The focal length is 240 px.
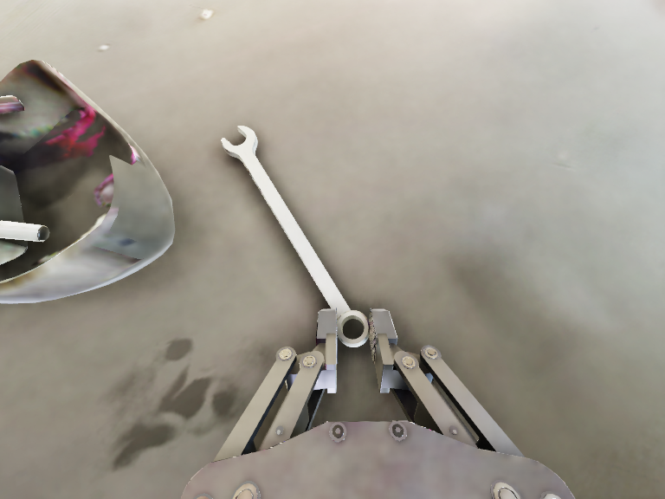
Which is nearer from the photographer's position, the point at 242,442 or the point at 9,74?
the point at 242,442

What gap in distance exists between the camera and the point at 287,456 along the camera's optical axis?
0.203ft

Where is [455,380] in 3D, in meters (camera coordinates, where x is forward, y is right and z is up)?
(0.082, 0.042, -0.045)

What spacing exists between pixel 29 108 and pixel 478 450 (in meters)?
0.222

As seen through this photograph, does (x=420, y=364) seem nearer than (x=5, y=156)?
Yes

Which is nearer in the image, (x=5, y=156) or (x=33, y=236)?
(x=33, y=236)

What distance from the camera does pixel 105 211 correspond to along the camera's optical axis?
0.116m

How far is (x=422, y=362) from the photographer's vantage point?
91 millimetres

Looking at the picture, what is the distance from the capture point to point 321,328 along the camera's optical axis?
0.102 meters

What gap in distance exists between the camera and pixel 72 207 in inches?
4.59

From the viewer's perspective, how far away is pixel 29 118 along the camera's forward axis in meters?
0.114

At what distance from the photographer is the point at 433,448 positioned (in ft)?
0.206

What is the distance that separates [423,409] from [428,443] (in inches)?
0.52

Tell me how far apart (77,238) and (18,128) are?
6.0cm

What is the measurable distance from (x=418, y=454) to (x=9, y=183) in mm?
183

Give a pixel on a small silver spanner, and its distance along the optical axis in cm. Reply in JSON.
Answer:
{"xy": [308, 252], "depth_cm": 13.0}

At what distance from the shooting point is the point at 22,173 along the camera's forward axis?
116 mm

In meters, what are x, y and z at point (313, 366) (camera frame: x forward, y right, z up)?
(0.087, -0.007, -0.042)
